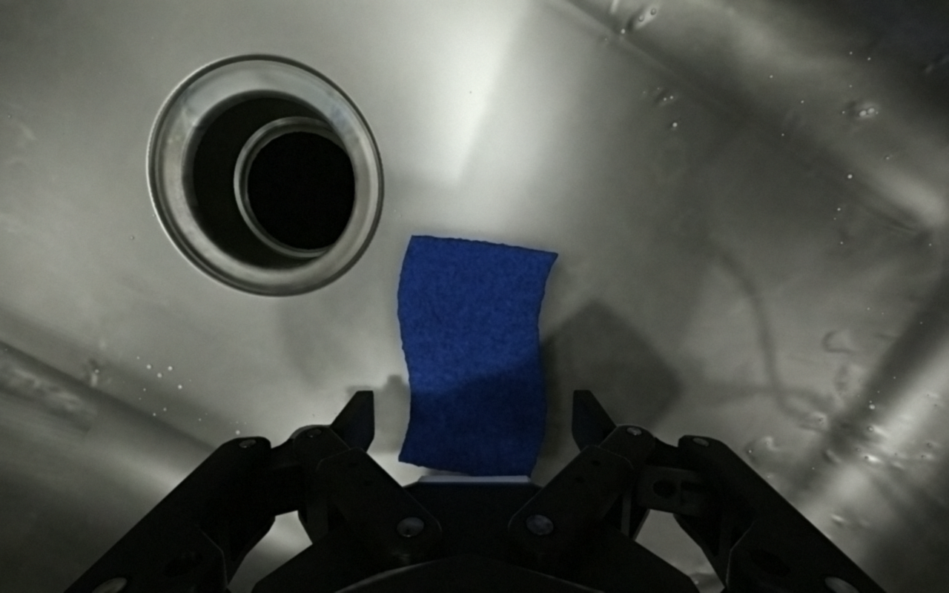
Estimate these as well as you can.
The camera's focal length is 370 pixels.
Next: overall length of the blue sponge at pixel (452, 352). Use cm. About 11 centimeters
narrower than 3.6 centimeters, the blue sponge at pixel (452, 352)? No
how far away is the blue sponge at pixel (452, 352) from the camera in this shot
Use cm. About 18 centimeters
